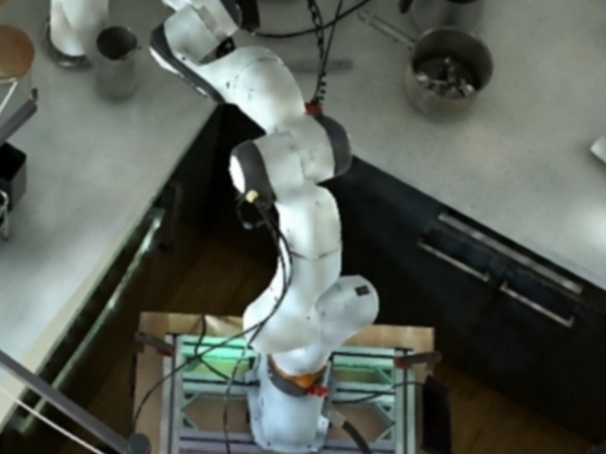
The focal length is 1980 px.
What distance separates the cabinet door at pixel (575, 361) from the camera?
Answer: 437 cm
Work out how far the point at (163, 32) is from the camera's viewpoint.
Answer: 369 cm
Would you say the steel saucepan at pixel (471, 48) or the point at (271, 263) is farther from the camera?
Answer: The point at (271, 263)
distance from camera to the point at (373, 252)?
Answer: 442 cm
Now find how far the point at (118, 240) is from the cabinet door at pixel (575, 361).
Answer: 111 cm
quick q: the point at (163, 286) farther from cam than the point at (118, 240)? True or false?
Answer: True
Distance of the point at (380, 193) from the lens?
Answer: 418 cm
